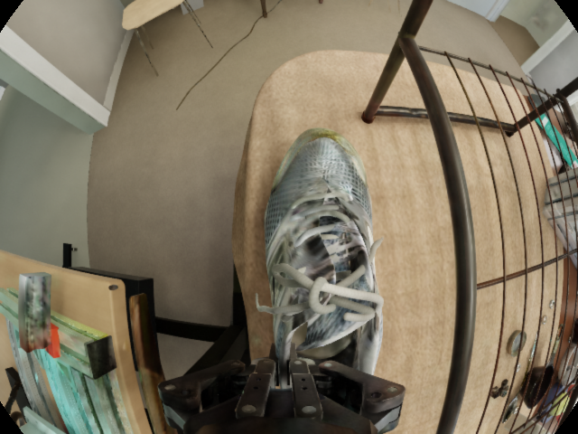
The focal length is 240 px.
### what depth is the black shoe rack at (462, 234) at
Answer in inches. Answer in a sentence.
Seen from the camera, the black shoe rack at (462, 234) lies at a depth of 4.5 inches.

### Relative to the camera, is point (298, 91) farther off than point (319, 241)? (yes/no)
Yes

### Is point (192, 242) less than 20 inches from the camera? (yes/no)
No

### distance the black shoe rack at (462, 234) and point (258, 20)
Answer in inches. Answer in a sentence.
The estimated distance from point (258, 20) to the black shoe rack at (462, 234) is 70.0 inches.

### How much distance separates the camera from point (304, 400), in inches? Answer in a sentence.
The distance from the camera to point (304, 400) is 3.3 inches.

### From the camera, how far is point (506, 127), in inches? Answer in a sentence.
Point (506, 127) sits 9.8 inches from the camera.

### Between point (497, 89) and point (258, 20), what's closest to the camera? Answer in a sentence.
Of point (497, 89) and point (258, 20), nearest the camera position is point (497, 89).

